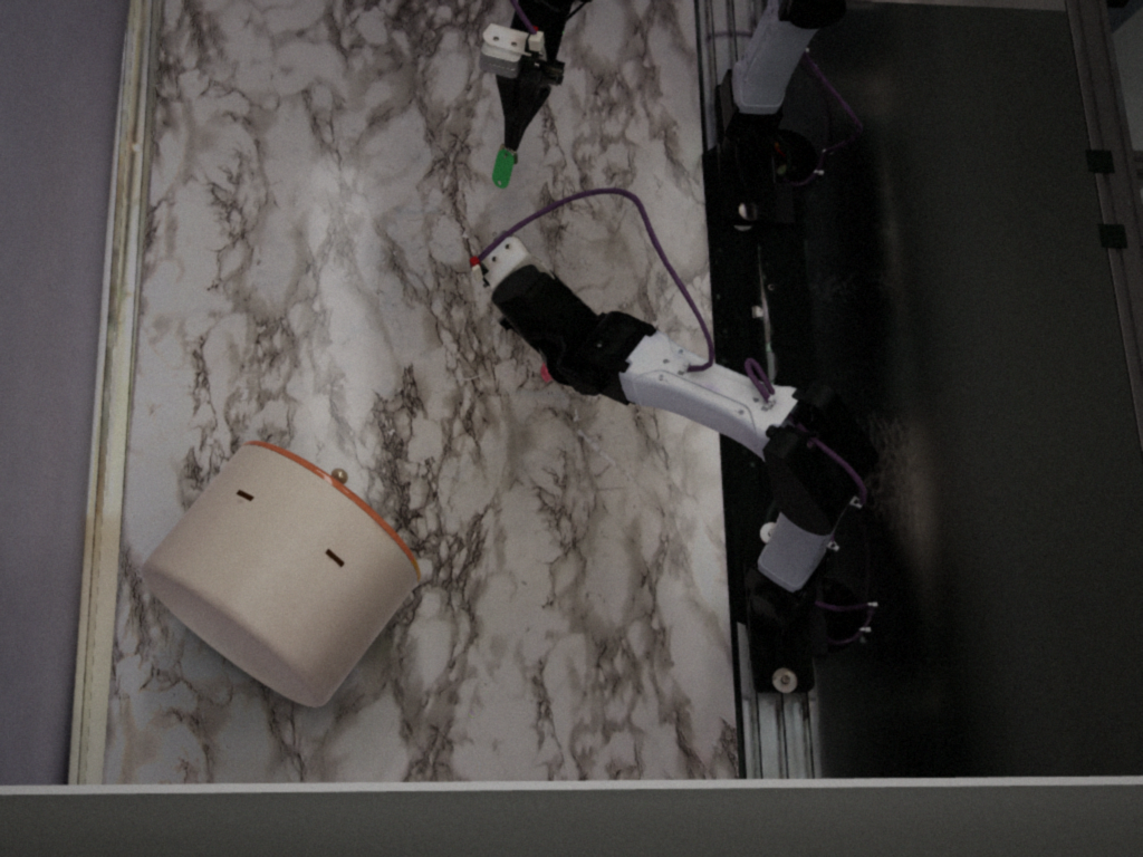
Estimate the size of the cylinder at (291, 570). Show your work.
Actual size ~ 23.5 cm
Edge pixels: (200, 494), (374, 639)
Apparent size = sqrt((374 - 200)**2 + (639 - 494)**2) = 226 px
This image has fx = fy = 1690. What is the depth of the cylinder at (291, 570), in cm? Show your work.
Distance from the camera = focal length * actual size / apparent size = 1690 * 23.5 / 226 = 175.7 cm
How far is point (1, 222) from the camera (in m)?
1.533
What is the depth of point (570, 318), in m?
1.710
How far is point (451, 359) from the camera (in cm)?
206.0
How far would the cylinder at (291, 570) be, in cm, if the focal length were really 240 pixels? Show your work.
Distance from the camera = focal length * actual size / apparent size = 240 * 23.5 / 226 = 25.0 cm
